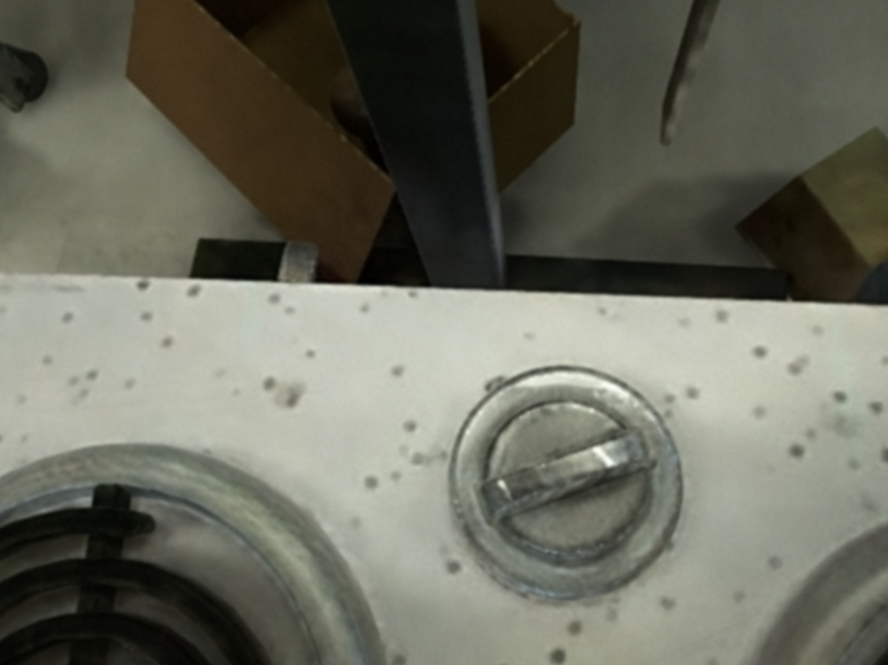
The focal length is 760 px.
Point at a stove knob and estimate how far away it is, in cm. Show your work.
Location: (598, 468)
Endpoints: (489, 443), (639, 513)
Span in the image = √((639 - 489)² + (513 - 443)²) = 166 px
Real span ≈ 3.6 cm
Depth = focal length · real span / span in the image = 760 · 3.6 / 166 = 16.5 cm
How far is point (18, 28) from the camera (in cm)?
97.0
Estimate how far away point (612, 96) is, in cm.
84.9
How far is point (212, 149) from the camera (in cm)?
79.0
